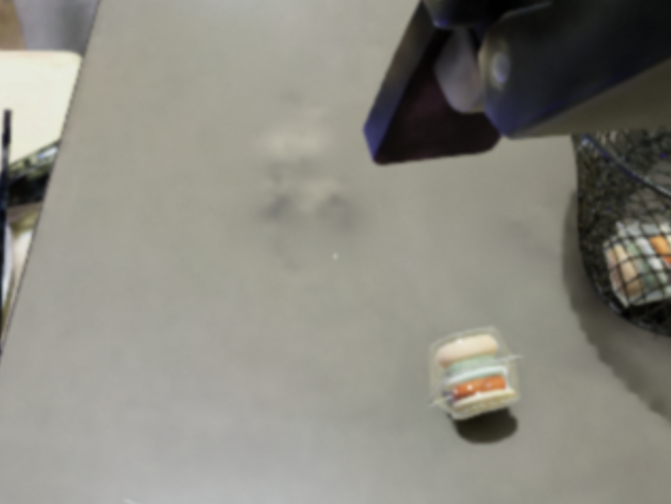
The image puts the spot at pixel (202, 312) at a depth of 48.0 cm.
From the lens, the spot at pixel (324, 111) is about 56.7 cm away.
Seen from the camera, the spot at pixel (498, 113) lies at a depth of 12.4 cm.
The spot at pixel (646, 329) sits 47.8 cm from the camera.
